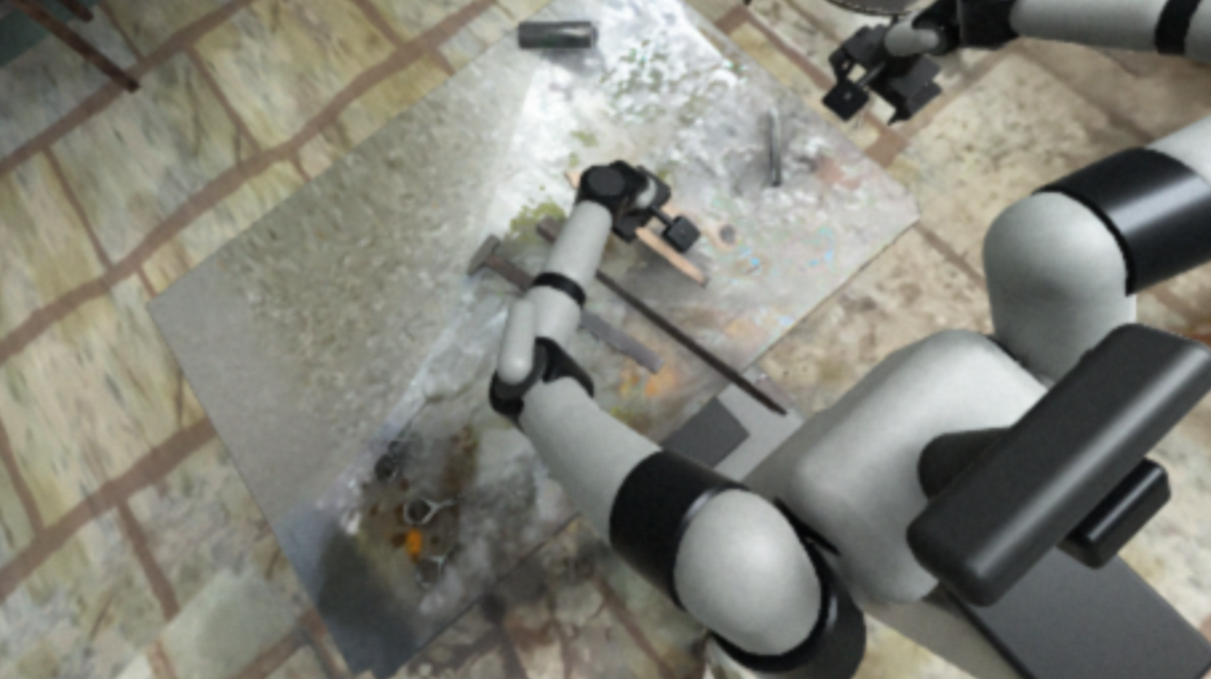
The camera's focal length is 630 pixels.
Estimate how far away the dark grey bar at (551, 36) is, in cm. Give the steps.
Actual size ≈ 13.6 cm
Opposite edges: (515, 36), (590, 36)
Size in the image = 590 - 515 = 75 px
Depth = focal length · actual size / size in the image = 630 · 13.6 / 75 = 114.2 cm
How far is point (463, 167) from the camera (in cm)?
112.7
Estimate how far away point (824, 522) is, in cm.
44.3
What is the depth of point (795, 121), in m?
1.077
